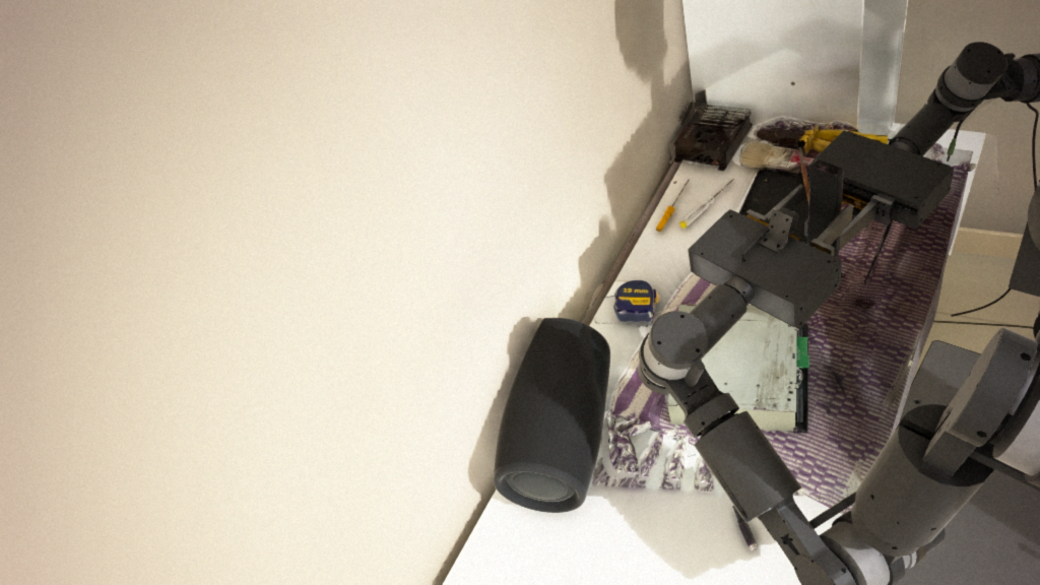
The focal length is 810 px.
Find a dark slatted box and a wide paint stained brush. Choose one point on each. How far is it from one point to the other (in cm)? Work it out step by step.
Dark slatted box: at (700, 142), depth ≈ 142.1 cm
Wide paint stained brush: at (776, 153), depth ≈ 138.6 cm
Offset in the image plane ≈ 12.5 cm
Depth offset = 142.1 - 138.6 = 3.5 cm
Total distance = sqrt(offset in the image plane^2 + depth offset^2) = sqrt(12.5^2 + 3.5^2) = 13.0 cm
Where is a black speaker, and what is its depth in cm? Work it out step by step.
Location: (564, 353)
Opposite edges: (533, 509), (575, 319)
Span in pixels = sqrt((575 - 533)^2 + (509 - 319)^2) = 195 px
Physical span ≈ 25.8 cm
Depth = focal length * physical span / span in pixels = 810 * 25.8 / 195 = 107.2 cm
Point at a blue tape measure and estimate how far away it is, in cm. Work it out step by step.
Location: (627, 309)
Opposite edges: (615, 300), (658, 302)
Span in pixels = sqrt((658 - 615)^2 + (302 - 300)^2) = 43 px
Physical span ≈ 6.4 cm
Depth = focal length * physical span / span in pixels = 810 * 6.4 / 43 = 120.6 cm
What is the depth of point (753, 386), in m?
1.06
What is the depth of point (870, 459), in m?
1.01
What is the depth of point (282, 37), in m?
0.66
